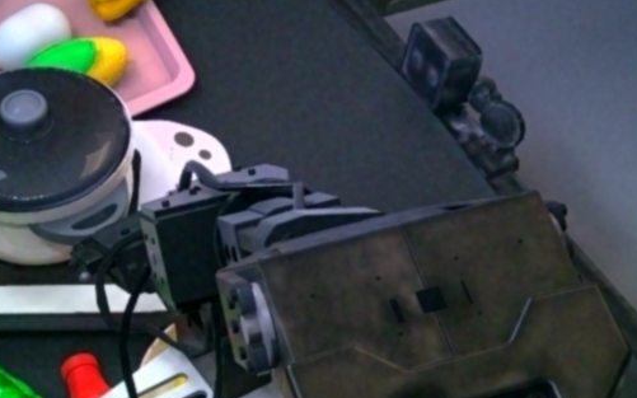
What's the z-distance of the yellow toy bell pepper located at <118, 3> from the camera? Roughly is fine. 1.3 m
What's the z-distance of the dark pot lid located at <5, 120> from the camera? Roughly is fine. 1.1 m
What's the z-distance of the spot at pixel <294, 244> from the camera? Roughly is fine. 0.6 m
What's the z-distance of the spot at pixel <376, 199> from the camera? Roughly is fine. 1.3 m
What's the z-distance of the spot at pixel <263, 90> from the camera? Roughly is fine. 1.3 m
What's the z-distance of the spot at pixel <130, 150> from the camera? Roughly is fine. 1.2 m
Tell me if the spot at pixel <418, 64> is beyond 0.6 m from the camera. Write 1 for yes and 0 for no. 1
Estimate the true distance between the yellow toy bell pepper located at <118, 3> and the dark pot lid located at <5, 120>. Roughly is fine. 0.2 m
